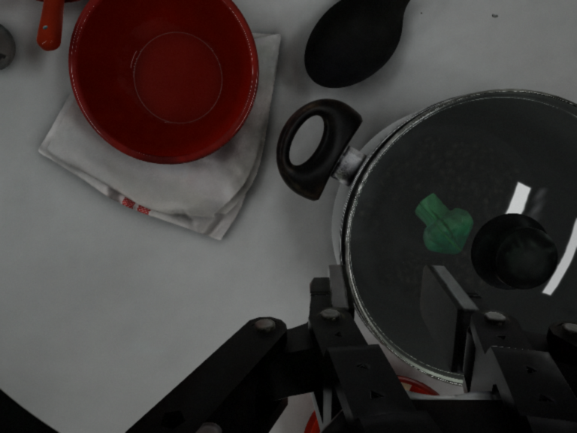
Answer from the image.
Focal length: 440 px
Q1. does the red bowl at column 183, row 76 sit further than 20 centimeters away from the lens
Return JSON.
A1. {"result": true}

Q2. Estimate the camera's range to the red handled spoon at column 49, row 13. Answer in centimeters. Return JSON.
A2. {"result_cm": 35.5}

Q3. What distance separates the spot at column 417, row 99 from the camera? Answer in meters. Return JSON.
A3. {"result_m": 0.447}

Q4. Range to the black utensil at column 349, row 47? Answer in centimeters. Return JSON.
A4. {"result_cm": 43.2}

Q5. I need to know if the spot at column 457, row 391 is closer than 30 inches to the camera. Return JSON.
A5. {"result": true}

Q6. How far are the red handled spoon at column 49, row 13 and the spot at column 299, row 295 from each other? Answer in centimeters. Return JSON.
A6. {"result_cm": 34.6}

